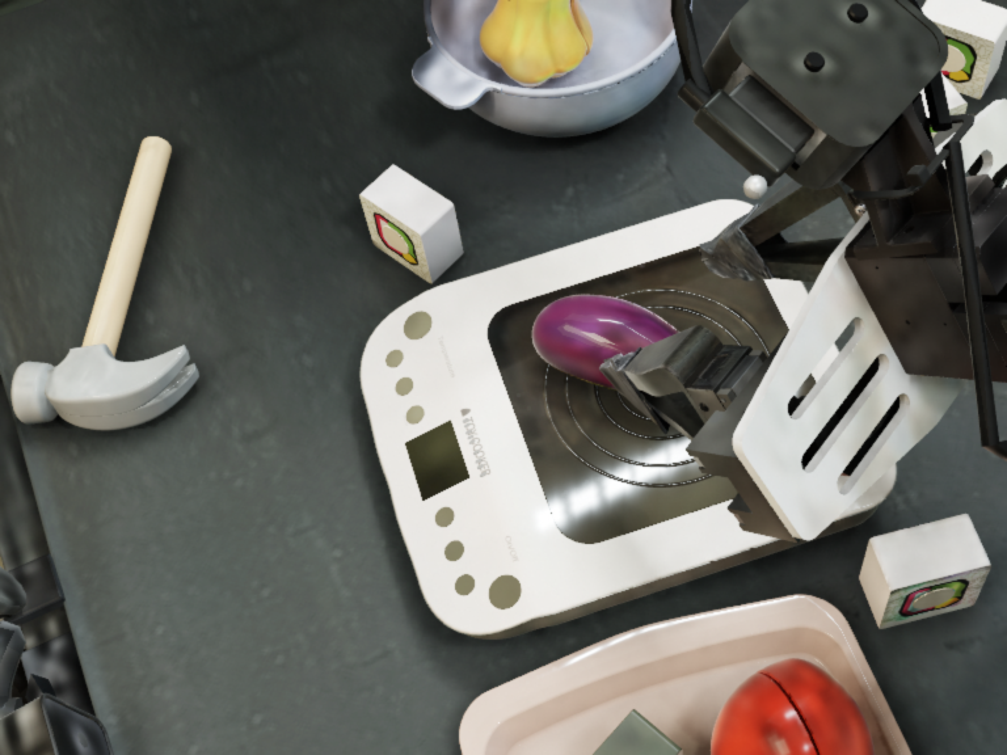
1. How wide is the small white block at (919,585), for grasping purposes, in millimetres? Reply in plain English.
Somewhere near 50 millimeters.
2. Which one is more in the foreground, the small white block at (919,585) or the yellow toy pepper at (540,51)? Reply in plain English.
Closer: the small white block
